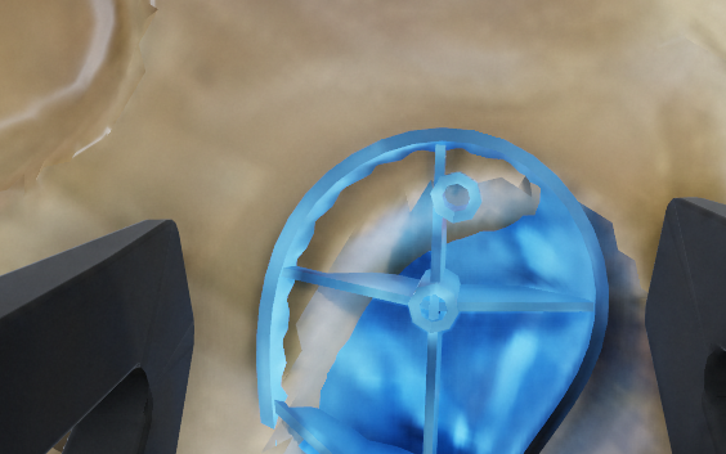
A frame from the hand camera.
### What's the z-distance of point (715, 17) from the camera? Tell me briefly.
85 mm or so.

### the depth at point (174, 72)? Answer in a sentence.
Its depth is about 91 mm.

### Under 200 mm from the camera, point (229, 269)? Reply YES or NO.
YES

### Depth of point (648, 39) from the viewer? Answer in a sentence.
That's 84 mm.

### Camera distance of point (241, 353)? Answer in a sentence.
The camera is 91 mm from point (241, 353).

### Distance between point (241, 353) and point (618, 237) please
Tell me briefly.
About 44 mm, straight-line.

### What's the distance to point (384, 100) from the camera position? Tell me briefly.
Looks like 89 mm.

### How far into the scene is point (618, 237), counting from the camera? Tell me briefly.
Looks like 88 mm.

